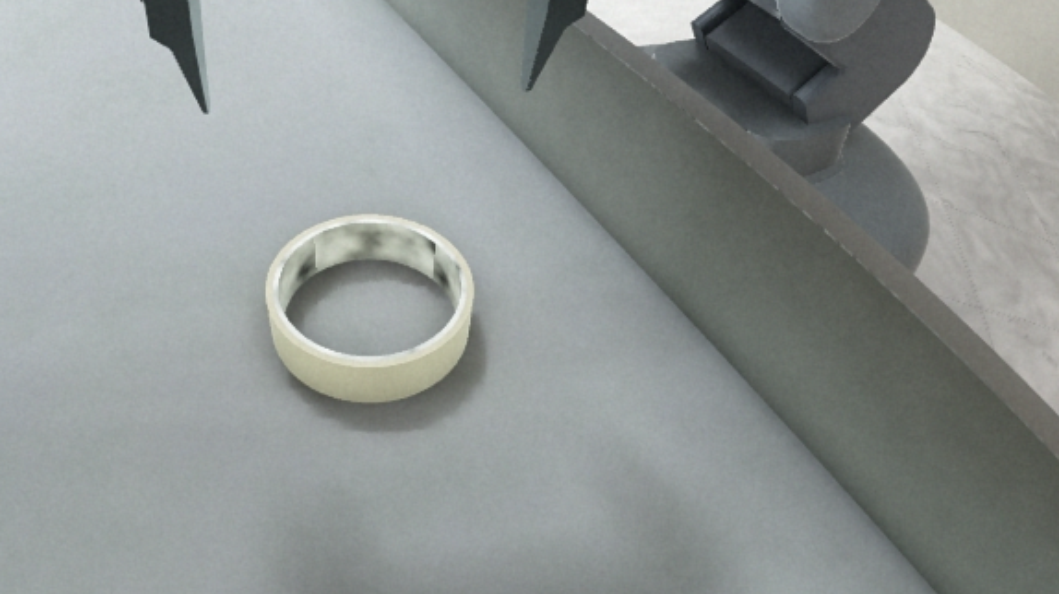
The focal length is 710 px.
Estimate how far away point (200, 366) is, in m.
0.259
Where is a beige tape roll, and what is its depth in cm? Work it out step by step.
Location: (393, 379)
Opposite edges: (267, 308), (471, 308)
Size in pixels = 471 - 267 = 204 px
Real size ≈ 8.1 cm
Depth = focal length · real size / size in pixels = 710 · 8.1 / 204 = 28.2 cm
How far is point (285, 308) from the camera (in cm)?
28.8
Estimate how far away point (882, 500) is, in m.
0.253
